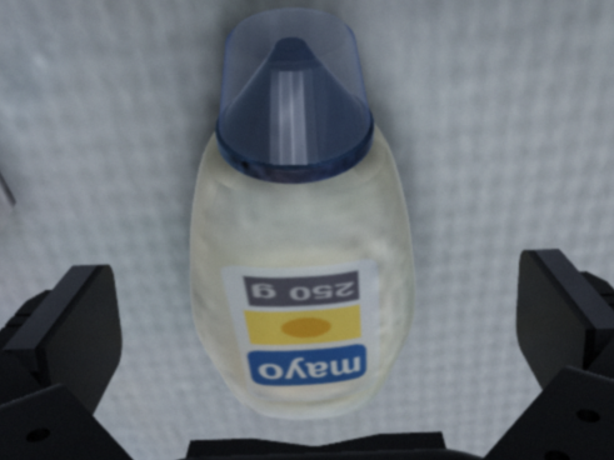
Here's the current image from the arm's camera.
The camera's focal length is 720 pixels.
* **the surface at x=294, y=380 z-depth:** 25.1 cm
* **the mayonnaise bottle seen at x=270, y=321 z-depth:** 23.1 cm
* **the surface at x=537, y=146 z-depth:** 23.9 cm
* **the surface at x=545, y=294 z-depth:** 13.0 cm
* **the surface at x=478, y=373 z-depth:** 32.2 cm
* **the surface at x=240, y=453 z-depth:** 8.7 cm
